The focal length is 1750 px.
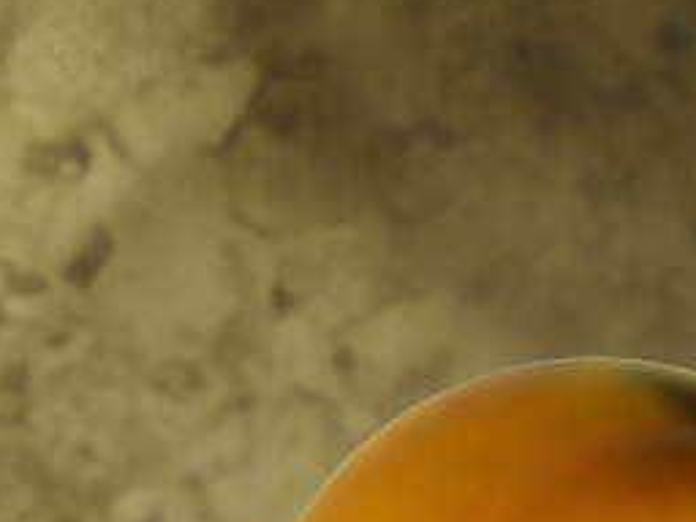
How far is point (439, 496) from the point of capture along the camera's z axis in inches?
5.59

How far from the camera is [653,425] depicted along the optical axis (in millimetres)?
144

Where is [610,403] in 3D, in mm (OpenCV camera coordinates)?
(22, 12, 146)

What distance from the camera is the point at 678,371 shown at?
0.507 ft

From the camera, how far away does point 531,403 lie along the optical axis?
0.147m

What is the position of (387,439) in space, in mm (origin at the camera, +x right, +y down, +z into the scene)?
(3, 15, 154)

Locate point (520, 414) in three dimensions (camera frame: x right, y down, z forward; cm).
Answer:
(1.4, 1.3, 14.6)

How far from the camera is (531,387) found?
15.0 centimetres

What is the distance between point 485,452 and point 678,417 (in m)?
0.017

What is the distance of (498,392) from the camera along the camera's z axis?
0.495ft

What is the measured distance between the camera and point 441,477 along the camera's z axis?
144 mm

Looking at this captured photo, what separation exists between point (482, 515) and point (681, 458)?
17 millimetres

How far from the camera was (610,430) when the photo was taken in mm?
143

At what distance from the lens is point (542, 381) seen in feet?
0.494
